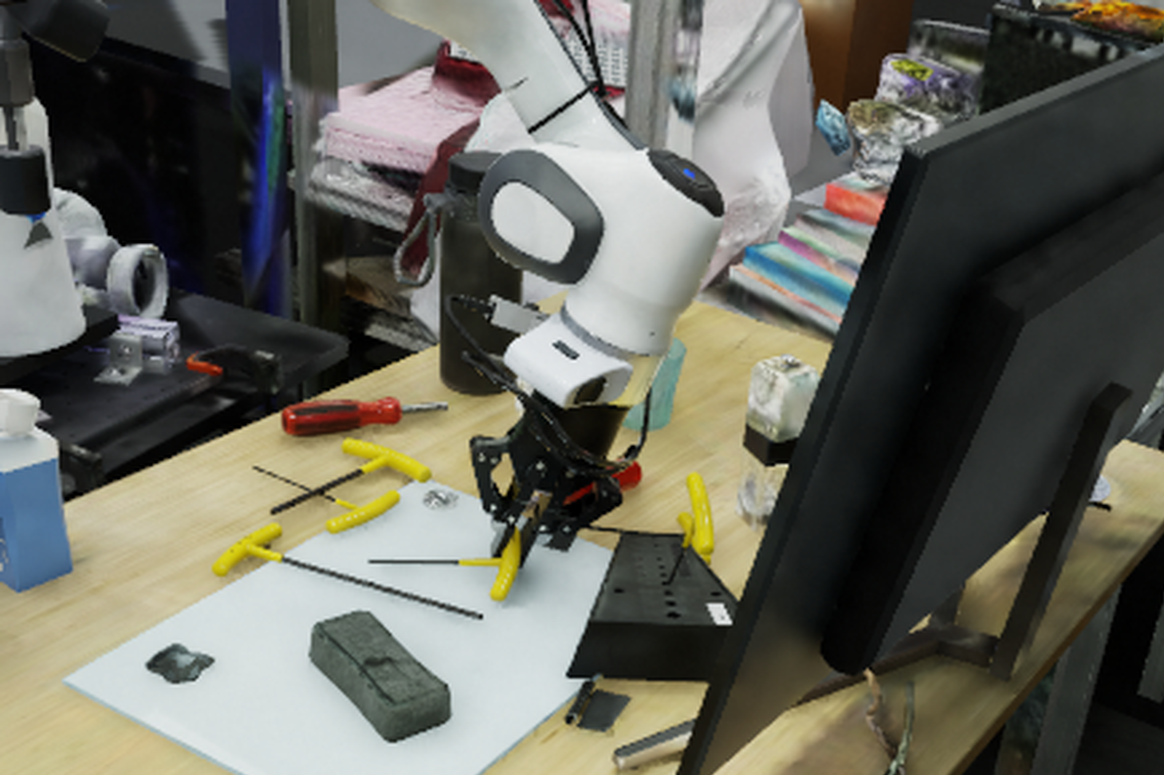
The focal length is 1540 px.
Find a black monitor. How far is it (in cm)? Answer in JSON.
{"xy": [1066, 197], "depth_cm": 90.9}
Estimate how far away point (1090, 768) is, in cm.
234.9
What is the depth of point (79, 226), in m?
1.763
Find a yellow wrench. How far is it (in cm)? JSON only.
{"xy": [505, 577], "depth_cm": 122.9}
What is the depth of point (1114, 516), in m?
1.461
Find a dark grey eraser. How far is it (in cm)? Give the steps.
Position in the image: (366, 663)
Opposite edges: (353, 702), (406, 649)
Size in the image = sqrt((406 - 353)**2 + (702 - 649)**2) = 75 px
Physical size ~ 5.4 cm
Depth = focal length * physical size / size in the image = 1540 * 5.4 / 75 = 110.9 cm
